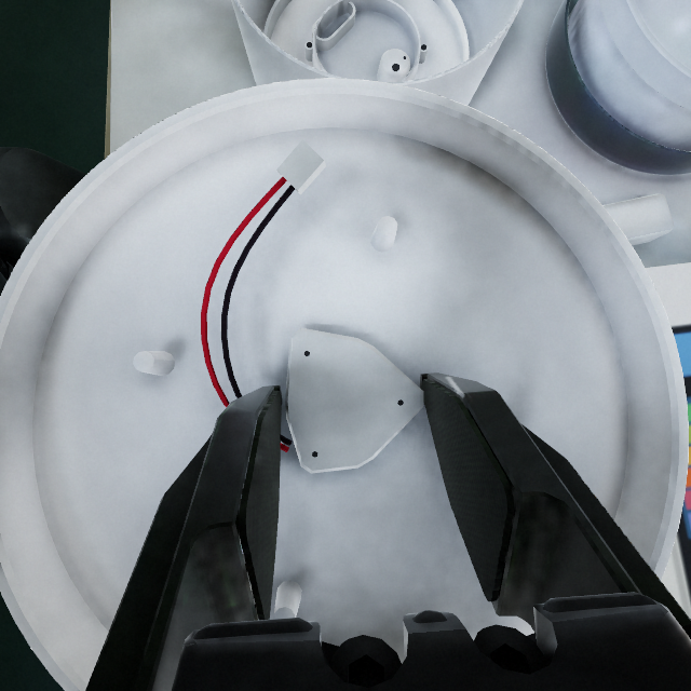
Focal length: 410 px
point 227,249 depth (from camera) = 3 in
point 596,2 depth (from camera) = 10 in
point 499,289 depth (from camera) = 5 in
